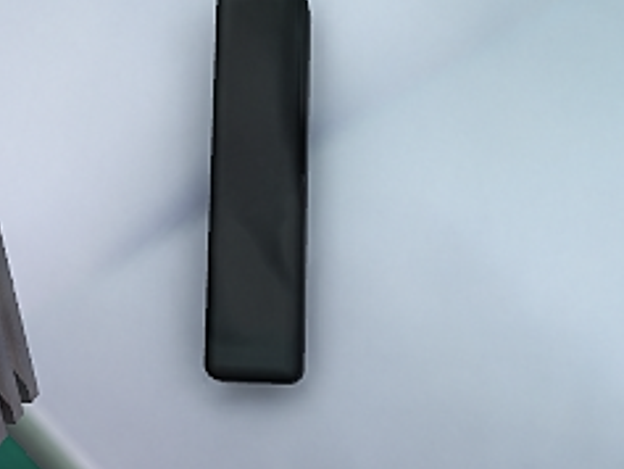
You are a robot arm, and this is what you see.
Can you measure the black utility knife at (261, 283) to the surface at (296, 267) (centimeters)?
0.9 centimeters
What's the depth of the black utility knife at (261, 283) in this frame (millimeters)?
169 millimeters
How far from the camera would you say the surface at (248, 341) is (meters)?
0.165 meters
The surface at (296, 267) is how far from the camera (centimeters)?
17.1 centimeters
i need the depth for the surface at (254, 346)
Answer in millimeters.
165 millimeters
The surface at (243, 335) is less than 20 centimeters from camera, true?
yes
